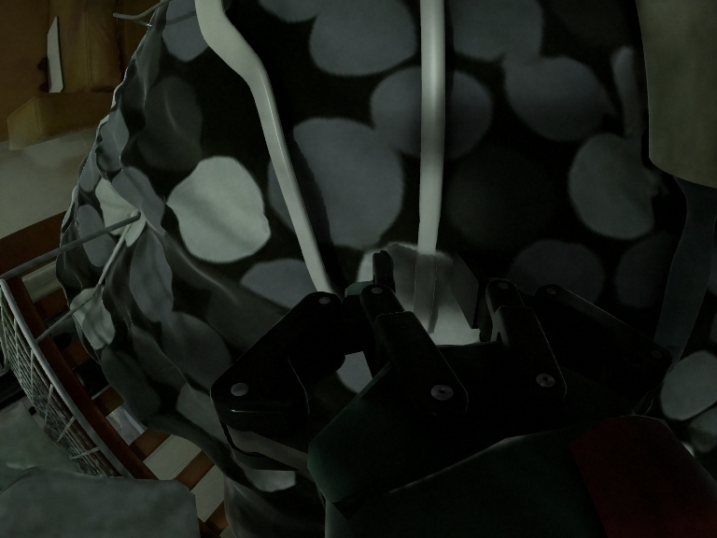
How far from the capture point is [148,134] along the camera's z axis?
0.242 metres

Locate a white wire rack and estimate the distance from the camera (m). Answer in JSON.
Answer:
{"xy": [71, 403], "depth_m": 0.171}

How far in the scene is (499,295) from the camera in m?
0.117

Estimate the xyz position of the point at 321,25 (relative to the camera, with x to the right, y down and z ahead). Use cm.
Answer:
(-1.9, -12.6, 15.5)

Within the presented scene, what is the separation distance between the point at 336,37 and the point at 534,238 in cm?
14.0

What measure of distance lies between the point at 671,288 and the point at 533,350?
0.409 feet

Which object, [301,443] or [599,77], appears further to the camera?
[599,77]

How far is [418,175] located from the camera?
162 millimetres

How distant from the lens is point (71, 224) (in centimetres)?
42.8

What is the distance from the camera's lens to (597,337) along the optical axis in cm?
9.8

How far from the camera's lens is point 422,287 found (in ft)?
0.589

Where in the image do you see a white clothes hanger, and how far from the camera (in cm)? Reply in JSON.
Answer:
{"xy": [432, 155], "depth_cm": 15.0}

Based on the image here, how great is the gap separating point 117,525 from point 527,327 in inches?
9.59

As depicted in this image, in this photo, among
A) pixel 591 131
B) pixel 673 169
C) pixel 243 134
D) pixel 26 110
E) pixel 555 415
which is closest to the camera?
pixel 555 415

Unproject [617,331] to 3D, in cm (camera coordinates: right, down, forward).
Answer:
(8.3, 2.0, 9.2)

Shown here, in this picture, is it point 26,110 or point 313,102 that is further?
point 26,110

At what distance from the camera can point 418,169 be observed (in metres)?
0.163

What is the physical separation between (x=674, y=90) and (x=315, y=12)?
0.561 feet

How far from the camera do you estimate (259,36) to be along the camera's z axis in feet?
0.540
